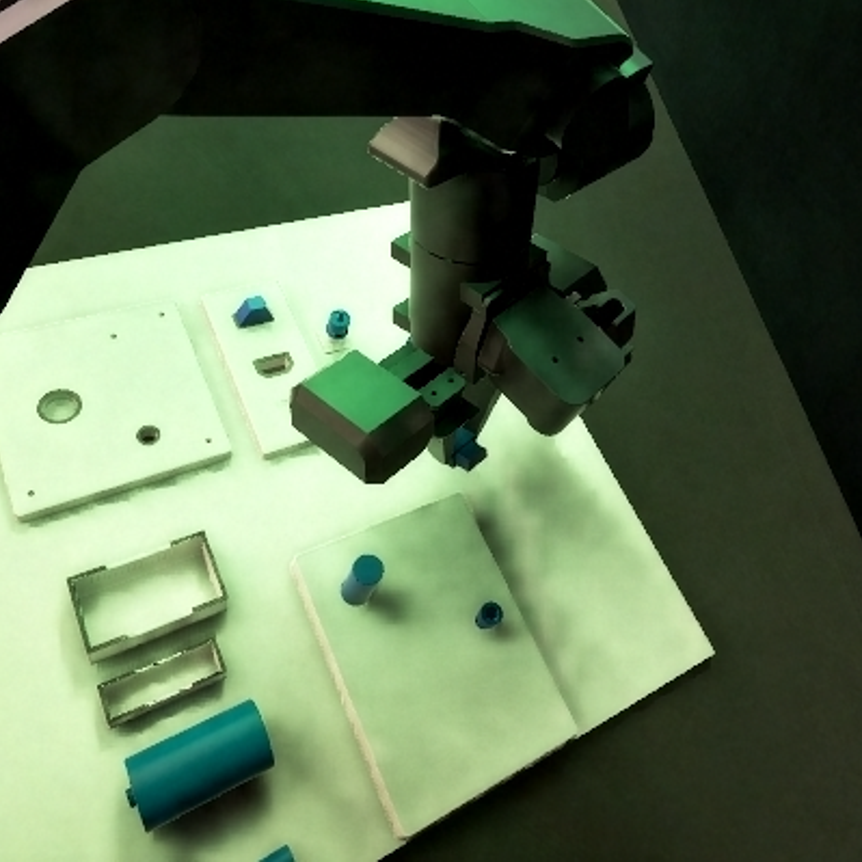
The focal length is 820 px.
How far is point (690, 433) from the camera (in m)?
0.605
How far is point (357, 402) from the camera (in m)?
0.368
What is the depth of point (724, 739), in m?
0.488
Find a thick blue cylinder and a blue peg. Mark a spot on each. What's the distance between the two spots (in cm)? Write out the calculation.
Thick blue cylinder: pixel (184, 757), depth ≈ 36.3 cm
Blue peg: pixel (351, 590), depth ≈ 42.6 cm
Gap across the image ≈ 8.2 cm
Depth gap = 42.6 - 36.3 = 6.3 cm
Straight-line distance = sqrt(gap across the image^2 + depth gap^2) = sqrt(8.2^2 + 6.3^2) = 10.3 cm
